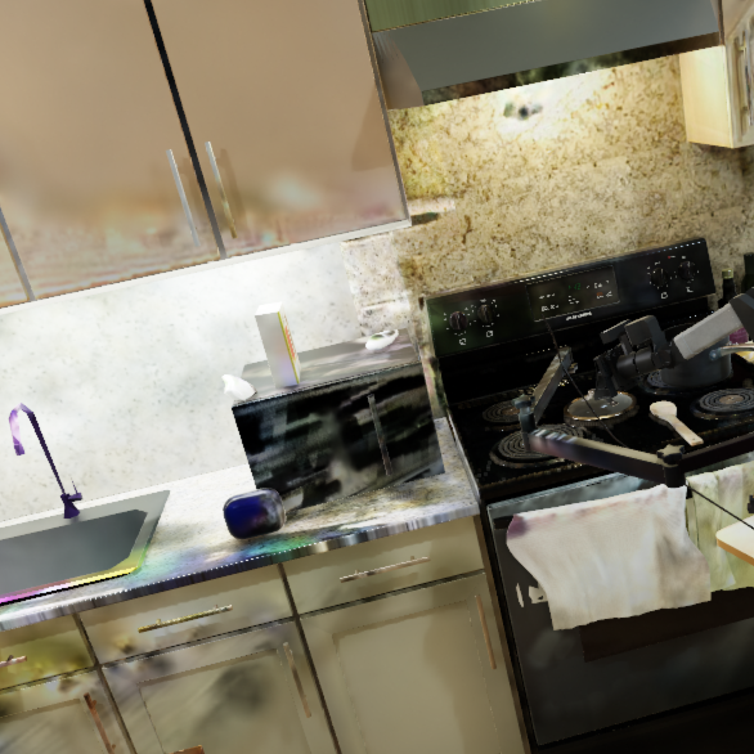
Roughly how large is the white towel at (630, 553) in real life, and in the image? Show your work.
Physical size ≈ 34.6 cm
Edges: (531, 574), (692, 541)
Size in the image = √((692 - 531)² + (574 - 541)²) = 164 px
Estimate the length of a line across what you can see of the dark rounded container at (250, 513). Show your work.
Physical size ≈ 12.7 cm
Edges: (225, 520), (283, 506)
Size in the image = √((283 - 225)² + (520 - 506)²) = 60 px
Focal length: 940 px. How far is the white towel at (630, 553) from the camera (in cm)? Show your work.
Distance = focal length · physical size / size in the image = 940 · 34.6 / 164 = 198.3 cm
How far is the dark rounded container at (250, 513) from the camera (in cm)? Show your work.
Distance = focal length · physical size / size in the image = 940 · 12.7 / 60 = 199.0 cm
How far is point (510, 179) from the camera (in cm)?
239.5
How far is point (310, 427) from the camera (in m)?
2.102
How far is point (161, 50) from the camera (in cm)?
190.7
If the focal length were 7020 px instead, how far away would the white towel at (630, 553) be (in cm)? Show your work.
Distance = focal length · physical size / size in the image = 7020 · 34.6 / 164 = 1481.0 cm
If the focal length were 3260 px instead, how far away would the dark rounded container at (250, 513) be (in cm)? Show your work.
Distance = focal length · physical size / size in the image = 3260 · 12.7 / 60 = 690.0 cm
